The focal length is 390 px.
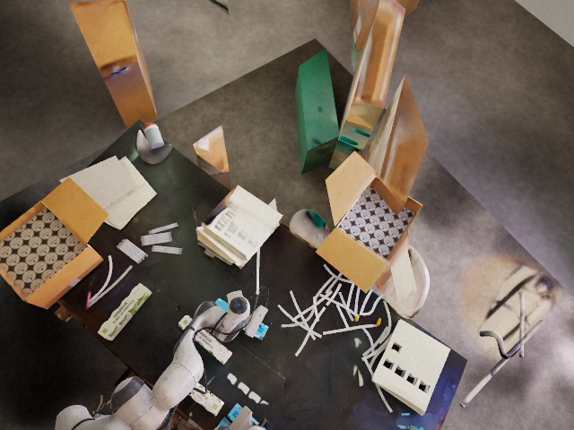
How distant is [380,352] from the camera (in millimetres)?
1883

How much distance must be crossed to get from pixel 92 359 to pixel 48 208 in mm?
1158

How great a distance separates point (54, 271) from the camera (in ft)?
5.75

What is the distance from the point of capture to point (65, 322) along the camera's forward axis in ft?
8.32

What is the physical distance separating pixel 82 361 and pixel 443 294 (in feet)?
8.14

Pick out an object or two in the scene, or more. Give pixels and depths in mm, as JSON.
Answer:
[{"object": "green yoghurt pack", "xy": [135, 301], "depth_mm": 1780}, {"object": "open brown cardboard carton", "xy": [88, 219], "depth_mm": 1799}]

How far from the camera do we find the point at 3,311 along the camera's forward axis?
2530 millimetres

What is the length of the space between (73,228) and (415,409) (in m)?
1.74

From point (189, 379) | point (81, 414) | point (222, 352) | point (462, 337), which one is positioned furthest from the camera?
point (462, 337)

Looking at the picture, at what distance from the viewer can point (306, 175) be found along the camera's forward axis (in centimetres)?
312.8

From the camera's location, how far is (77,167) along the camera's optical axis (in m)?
2.98

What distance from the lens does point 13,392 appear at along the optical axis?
235.7 cm

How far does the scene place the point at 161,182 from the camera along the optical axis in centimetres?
213.5

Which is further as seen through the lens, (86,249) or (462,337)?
(462,337)

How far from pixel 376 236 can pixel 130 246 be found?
4.099ft

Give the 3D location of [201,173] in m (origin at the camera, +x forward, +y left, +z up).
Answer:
(2.178, 0.477, 0.232)

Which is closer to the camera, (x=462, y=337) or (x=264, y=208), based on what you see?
(x=264, y=208)

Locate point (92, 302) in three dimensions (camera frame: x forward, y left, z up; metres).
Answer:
(1.855, 0.922, -0.415)
